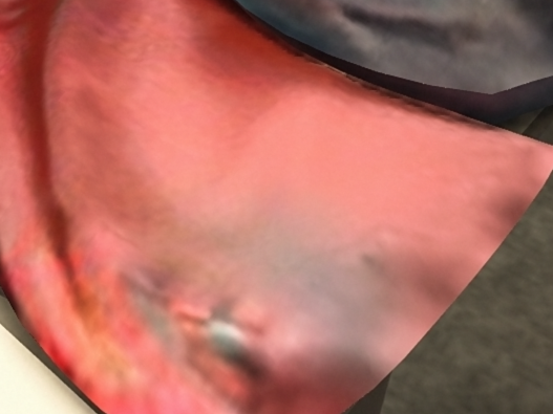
deeper of pixel <477, 390> and the red cloth at <70, 87>:
Pixel <477, 390>.
est. distance the red cloth at <70, 87> to pixel <70, 160>:
0.019m.
distance camera to pixel <80, 370>:
0.217m.
lens-to-pixel <70, 160> distance:
0.234m.
distance to pixel <256, 3> minus distance to pixel <351, 331>:
0.047m.
